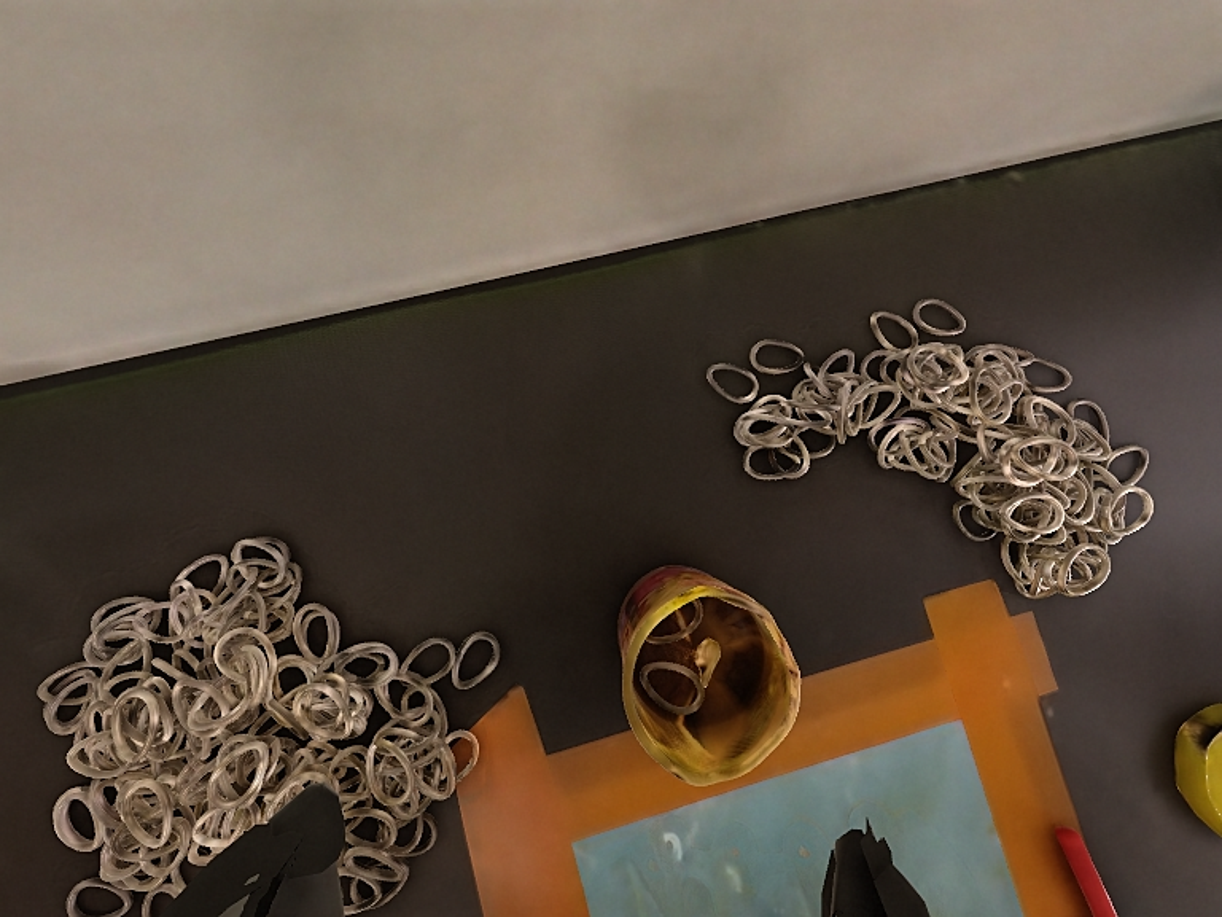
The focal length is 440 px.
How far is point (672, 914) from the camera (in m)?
0.216
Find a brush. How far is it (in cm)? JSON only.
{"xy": [1087, 882], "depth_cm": 21.3}
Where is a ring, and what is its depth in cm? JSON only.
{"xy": [1062, 585], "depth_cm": 21.2}
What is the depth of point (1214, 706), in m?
0.229
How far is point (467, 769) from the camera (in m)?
0.217
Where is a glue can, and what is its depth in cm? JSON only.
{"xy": [742, 717], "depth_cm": 18.8}
